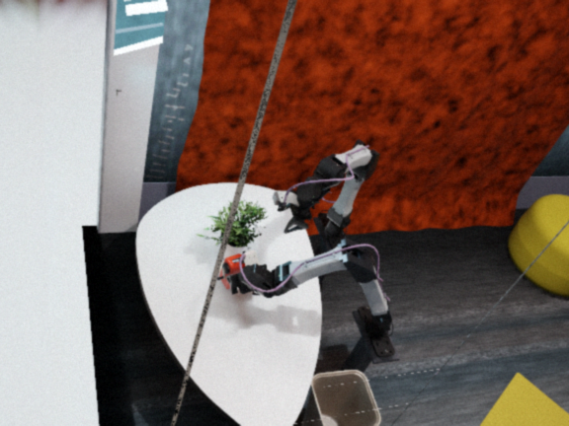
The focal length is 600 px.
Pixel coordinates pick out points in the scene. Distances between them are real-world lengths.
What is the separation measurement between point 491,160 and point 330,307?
1105 mm

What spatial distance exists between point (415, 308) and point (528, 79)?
1092 mm

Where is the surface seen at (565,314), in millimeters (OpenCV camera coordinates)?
(1339, 483, 2856)

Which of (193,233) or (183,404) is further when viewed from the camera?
(193,233)

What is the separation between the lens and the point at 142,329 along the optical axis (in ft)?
7.279

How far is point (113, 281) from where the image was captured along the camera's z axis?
2.331 metres

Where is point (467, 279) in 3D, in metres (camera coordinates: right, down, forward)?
(0.872, 0.318, 2.848)

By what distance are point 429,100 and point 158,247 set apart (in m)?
1.250

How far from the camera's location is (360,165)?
200.4cm

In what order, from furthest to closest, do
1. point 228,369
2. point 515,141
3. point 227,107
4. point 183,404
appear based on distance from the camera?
point 515,141
point 227,107
point 183,404
point 228,369

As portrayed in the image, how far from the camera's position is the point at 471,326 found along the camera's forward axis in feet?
8.686

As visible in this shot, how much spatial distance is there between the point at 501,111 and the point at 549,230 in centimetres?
61.3

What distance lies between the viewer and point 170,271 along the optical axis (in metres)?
2.075

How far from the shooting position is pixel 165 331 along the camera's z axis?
1.906 meters

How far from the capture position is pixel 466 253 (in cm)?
297.3

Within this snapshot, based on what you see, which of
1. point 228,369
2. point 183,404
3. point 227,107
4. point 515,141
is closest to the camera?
point 228,369

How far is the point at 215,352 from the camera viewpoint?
1902 mm

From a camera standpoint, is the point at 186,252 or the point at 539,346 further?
the point at 539,346

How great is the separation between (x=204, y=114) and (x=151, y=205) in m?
0.531

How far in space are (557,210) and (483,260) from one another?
422 mm

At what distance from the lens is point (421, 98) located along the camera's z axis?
244.1 centimetres

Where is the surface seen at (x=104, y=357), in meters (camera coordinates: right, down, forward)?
(-0.639, 0.513, 2.104)

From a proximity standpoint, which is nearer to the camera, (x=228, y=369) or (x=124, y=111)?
(x=228, y=369)
